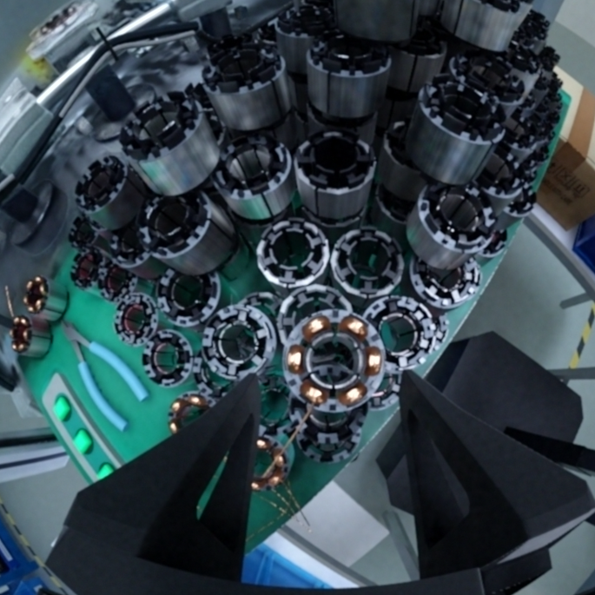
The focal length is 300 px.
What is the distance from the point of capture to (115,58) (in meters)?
0.115

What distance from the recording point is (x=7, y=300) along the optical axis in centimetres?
25.7

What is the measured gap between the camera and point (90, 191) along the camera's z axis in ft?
0.464

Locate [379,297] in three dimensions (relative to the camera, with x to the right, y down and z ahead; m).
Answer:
(0.041, 0.000, 0.149)

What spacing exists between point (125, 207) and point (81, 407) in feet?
0.577

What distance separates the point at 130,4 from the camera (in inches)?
12.68

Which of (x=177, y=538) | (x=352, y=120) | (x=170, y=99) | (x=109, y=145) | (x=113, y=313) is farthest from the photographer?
(x=109, y=145)

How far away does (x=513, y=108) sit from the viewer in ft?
0.307

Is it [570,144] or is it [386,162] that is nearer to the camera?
[386,162]

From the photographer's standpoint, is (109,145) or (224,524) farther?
(109,145)

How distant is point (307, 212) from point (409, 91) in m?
0.086

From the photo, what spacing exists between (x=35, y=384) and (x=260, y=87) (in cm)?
32.2

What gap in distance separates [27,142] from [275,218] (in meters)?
0.163

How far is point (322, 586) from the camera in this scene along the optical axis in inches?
12.56

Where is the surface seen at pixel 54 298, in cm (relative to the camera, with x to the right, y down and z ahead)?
(-21.5, 0.1, 20.9)

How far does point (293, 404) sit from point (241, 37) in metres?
0.235

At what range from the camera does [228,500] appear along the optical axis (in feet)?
0.262

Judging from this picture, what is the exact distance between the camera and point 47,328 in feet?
0.713

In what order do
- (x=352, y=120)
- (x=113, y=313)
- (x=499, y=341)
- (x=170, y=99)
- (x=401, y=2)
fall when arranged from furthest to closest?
(x=499, y=341)
(x=113, y=313)
(x=352, y=120)
(x=170, y=99)
(x=401, y=2)

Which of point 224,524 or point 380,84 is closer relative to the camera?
point 224,524

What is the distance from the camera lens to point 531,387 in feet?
2.405

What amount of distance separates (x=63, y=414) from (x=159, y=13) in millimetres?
312

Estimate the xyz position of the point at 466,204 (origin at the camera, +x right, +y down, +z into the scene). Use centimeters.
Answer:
(7.6, -4.2, 11.8)
